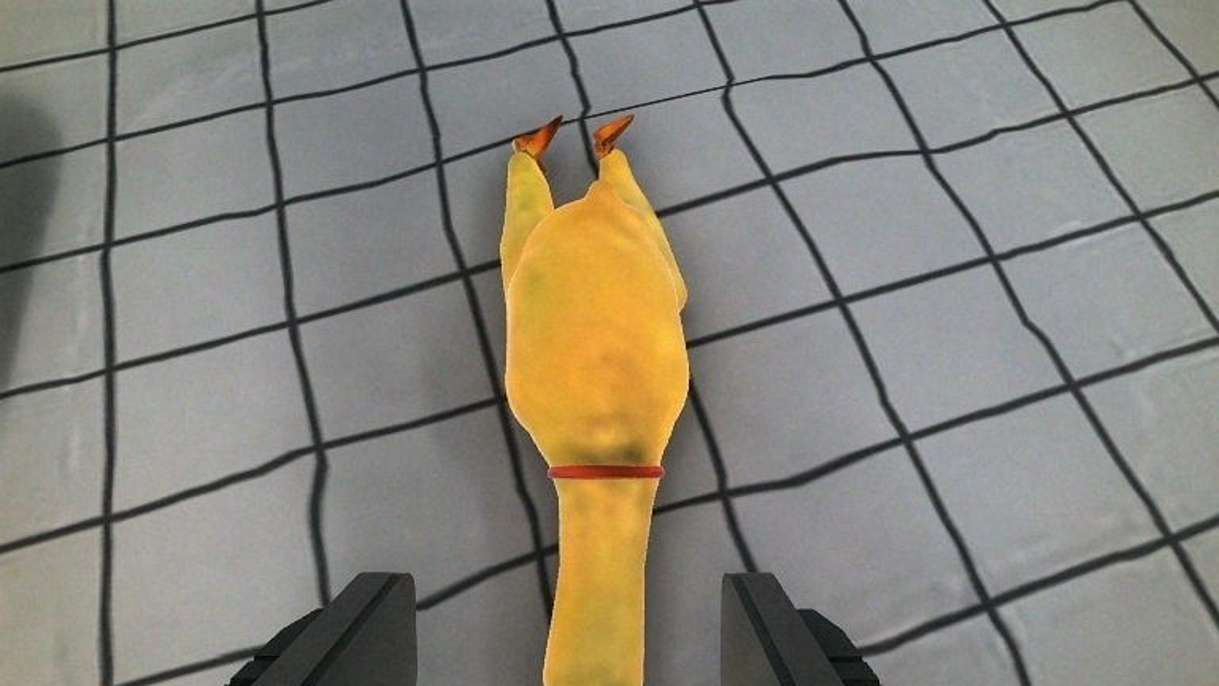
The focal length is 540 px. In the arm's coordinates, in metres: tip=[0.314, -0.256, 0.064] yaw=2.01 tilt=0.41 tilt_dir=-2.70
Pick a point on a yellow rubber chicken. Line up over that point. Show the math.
Yellow rubber chicken: at (613, 413)
Going straight down, the gripper lands at: (575, 623)
Error right in the picture ≈ 0.008 m
Error up in the picture ≈ 0.040 m
Picture right, in the arm's axes = (cos(yaw), sin(yaw)) = (cos(2.01), sin(2.01)) = (-0.425, 0.905)
Picture up, in the arm's axes = (-sin(yaw), cos(yaw)) = (-0.905, -0.425)
Move = error right · picture right + error up · picture up = 0.008 · (-0.425, 0.905) + 0.040 · (-0.905, -0.425) = (-0.040, -0.010) m
New position = tip + move = (0.314, -0.256) + (-0.040, -0.010) = (0.274, -0.266) m
Distance to move = √((-0.040)² + (-0.010)²) = 0.041 m
Lined up to begin with (within 0.02 m)? 0.041 ≥ 0.02, so no
